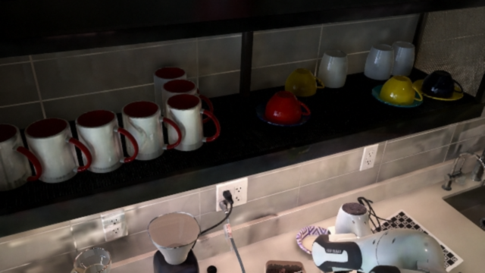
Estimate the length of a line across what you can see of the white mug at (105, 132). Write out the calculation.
Physical span ≈ 13.0 cm
Endpoints: (99, 109), (116, 168)
Span in the image = √((116 − 99)² + (168 − 109)²) = 61 px
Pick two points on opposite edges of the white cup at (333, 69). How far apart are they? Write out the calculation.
Physical span ≈ 11.6 cm
Endpoints: (333, 50), (333, 87)
Span in the image = 87 − 50 = 37 px
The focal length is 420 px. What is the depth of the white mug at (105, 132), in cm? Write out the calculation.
Depth = focal length × physical span / span in the image = 420 × 13.0 / 61 = 89.5 cm
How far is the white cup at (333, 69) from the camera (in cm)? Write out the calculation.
Depth = focal length × physical span / span in the image = 420 × 11.6 / 37 = 131.7 cm
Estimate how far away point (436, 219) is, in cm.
177.8
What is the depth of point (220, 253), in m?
1.57
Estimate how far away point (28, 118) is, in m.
1.04
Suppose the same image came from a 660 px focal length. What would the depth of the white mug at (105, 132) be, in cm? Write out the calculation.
Depth = focal length × physical span / span in the image = 660 × 13.0 / 61 = 140.7 cm
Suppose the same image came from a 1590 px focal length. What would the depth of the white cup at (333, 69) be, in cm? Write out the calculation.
Depth = focal length × physical span / span in the image = 1590 × 11.6 / 37 = 498.5 cm
